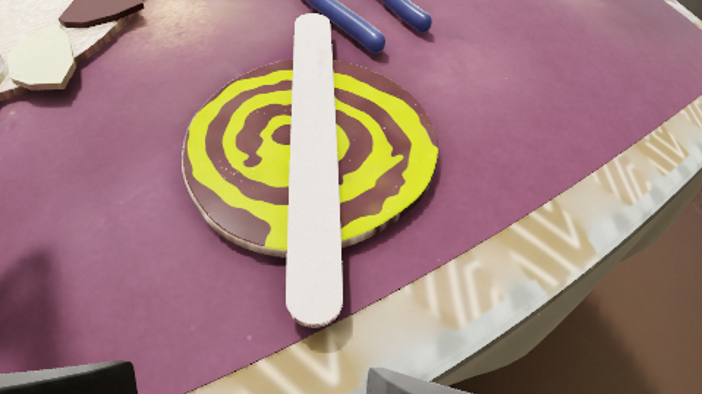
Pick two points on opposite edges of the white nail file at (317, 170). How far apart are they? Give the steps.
True size ≈ 1.9 cm
Edge pixels: (290, 170), (338, 170)
Apparent size = 338 - 290 = 48 px
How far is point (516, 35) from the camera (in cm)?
26.0
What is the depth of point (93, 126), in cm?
22.0
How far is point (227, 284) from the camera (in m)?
0.172
